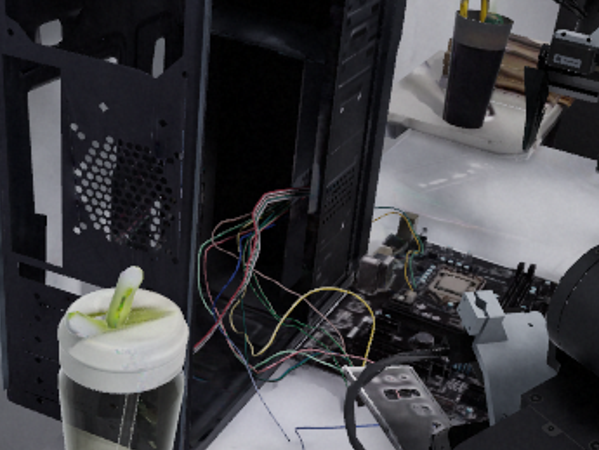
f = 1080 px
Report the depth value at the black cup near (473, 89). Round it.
156 centimetres

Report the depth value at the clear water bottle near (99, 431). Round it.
74 centimetres

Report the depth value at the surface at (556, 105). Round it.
173 centimetres

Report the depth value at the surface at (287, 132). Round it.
113 centimetres

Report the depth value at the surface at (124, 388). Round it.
72 centimetres

